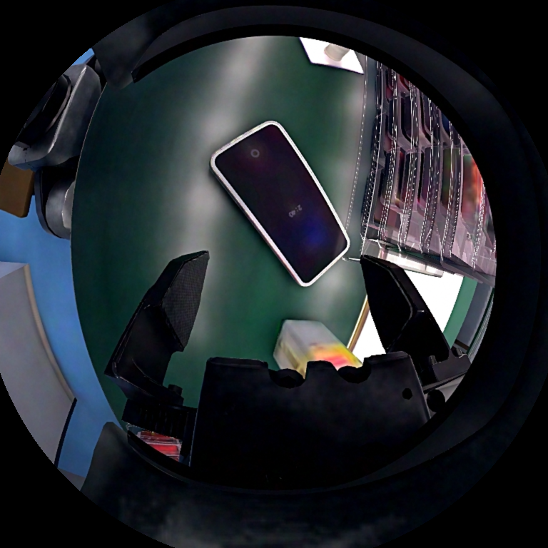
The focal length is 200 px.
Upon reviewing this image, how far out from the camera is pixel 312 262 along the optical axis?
20.1 centimetres

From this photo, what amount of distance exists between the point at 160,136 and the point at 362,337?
14.05 inches

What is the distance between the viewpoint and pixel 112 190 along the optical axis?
123 millimetres

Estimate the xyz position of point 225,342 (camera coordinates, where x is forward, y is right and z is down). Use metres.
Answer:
(0.206, -0.052, 0.075)

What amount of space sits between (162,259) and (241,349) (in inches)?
5.13

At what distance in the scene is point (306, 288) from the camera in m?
0.22

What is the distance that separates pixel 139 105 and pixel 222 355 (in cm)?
27.2

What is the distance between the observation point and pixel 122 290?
0.495 feet

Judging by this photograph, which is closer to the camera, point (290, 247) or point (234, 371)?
point (234, 371)

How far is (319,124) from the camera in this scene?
16.8cm

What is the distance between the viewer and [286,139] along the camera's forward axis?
0.502ft

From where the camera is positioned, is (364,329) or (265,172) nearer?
(265,172)

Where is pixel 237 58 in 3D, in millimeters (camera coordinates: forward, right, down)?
(115, -36, -216)

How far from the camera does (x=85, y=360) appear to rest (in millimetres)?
767

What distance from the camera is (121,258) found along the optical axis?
143 mm

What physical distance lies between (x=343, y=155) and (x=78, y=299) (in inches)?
12.63

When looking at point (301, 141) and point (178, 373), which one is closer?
point (301, 141)
